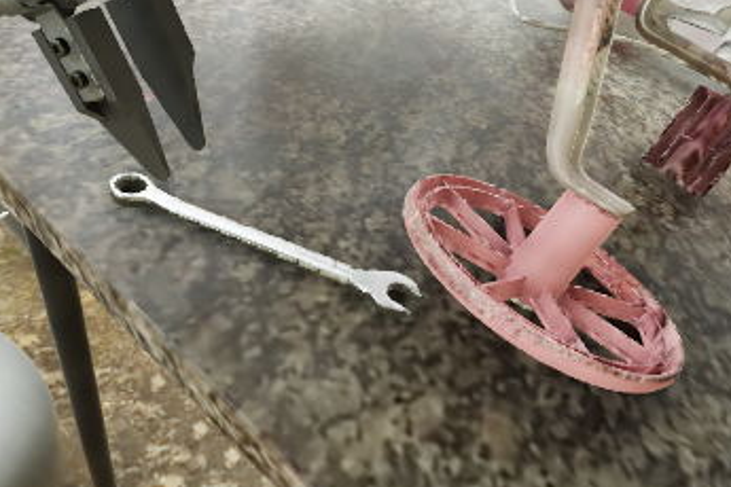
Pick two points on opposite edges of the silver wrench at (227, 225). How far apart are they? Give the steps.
Actual span ~ 13.1 cm
Edge pixels: (112, 178), (387, 291)
Apparent span = sqrt((387 - 112)**2 + (291 - 178)**2) = 297 px
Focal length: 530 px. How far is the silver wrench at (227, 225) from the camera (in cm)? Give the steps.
Depth = focal length * actual span / apparent span = 530 * 13.1 / 297 = 23.4 cm
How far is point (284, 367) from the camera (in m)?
0.192
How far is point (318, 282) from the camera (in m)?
0.225
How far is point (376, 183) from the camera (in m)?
0.285
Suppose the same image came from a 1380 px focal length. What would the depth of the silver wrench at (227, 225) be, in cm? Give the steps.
Depth = focal length * actual span / apparent span = 1380 * 13.1 / 297 = 60.9 cm
